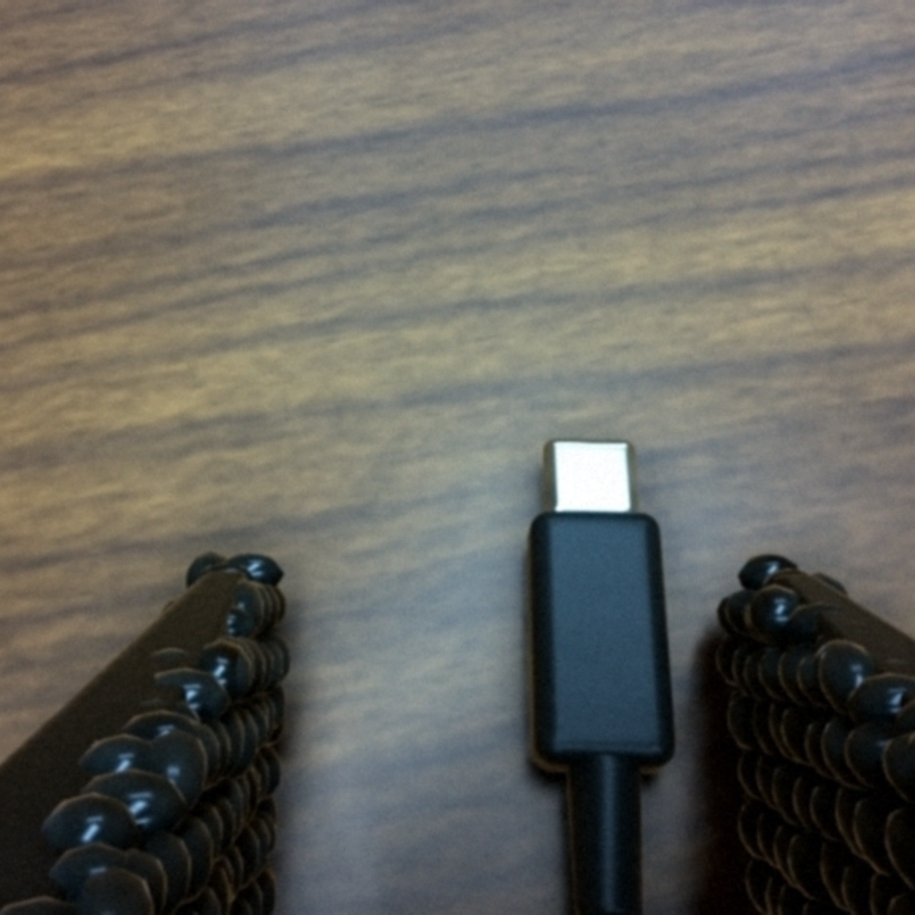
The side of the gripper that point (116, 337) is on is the left.
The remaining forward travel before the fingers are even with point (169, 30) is 67mm.
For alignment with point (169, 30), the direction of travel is left.
